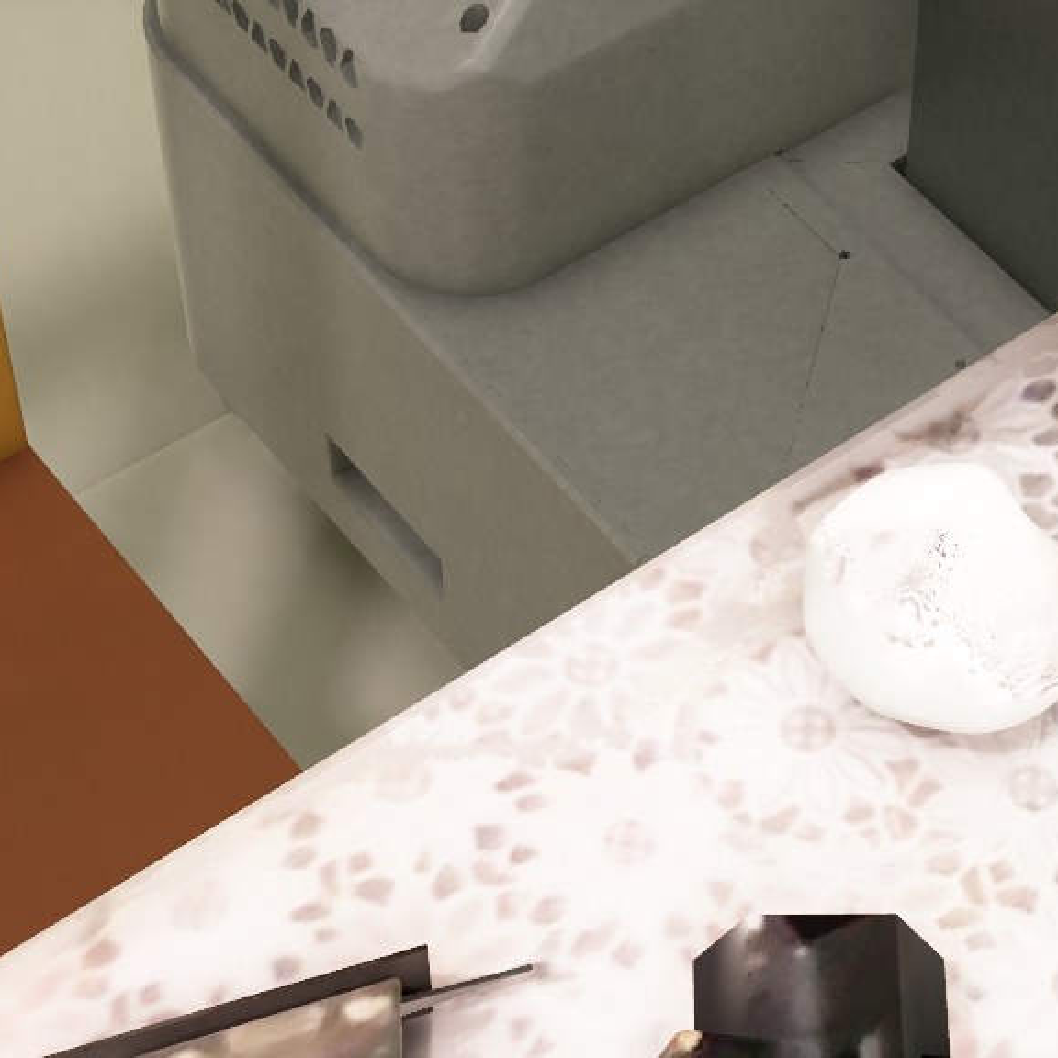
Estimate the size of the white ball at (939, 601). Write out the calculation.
True span ~ 4.7 cm
Edges: (843, 501), (1043, 710)
Span in the image = sqrt((1043 - 843)**2 + (710 - 501)**2) = 289 px
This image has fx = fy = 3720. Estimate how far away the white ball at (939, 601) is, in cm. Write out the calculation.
Depth = focal length * true span / span in the image = 3720 * 4.7 / 289 = 60.5 cm
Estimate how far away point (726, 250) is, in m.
1.351
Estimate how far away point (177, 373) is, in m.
1.643
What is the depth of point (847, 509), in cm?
60.8
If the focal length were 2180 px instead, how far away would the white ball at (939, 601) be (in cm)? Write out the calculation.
Depth = focal length * true span / span in the image = 2180 * 4.7 / 289 = 35.5 cm
